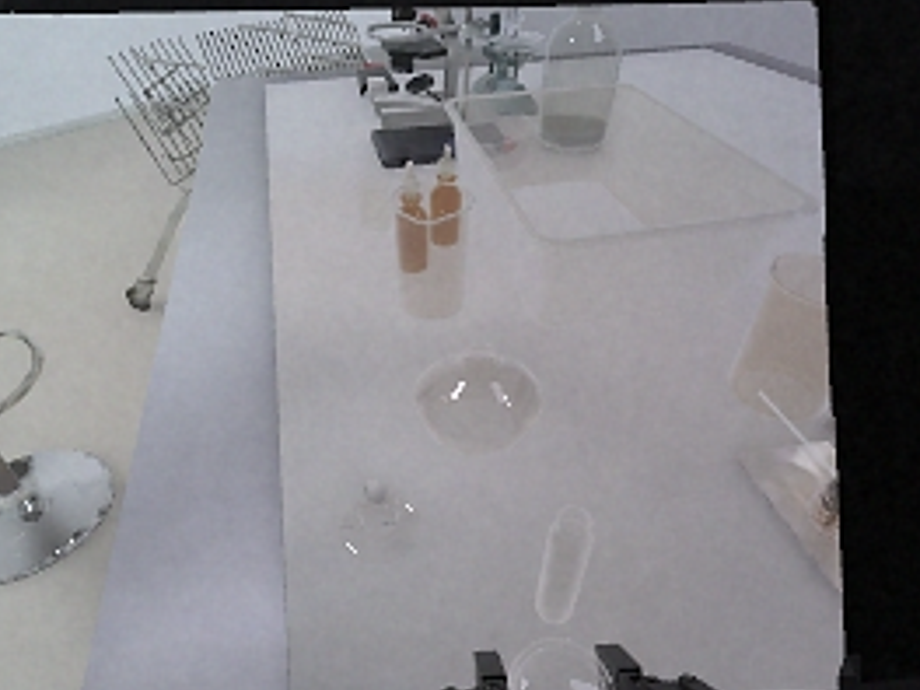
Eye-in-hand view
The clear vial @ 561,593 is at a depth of 27.9 cm.
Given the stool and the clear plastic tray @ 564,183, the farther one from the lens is the stool.
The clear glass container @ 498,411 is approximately 7.8 cm in width.
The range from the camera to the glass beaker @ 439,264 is 47.6 cm.
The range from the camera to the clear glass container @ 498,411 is 36.6 cm.
